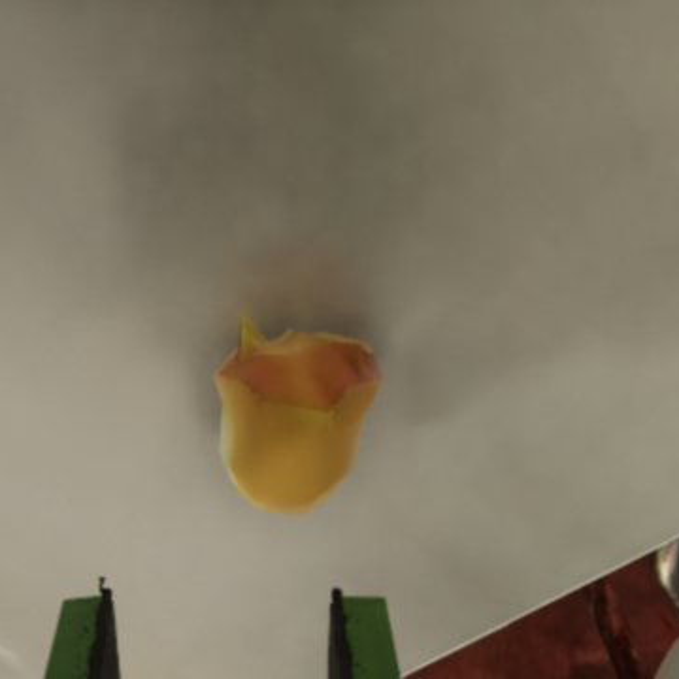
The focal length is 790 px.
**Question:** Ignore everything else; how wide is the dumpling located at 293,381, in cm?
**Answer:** 2.8 centimetres

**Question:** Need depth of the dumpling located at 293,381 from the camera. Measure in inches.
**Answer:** 5.7 inches

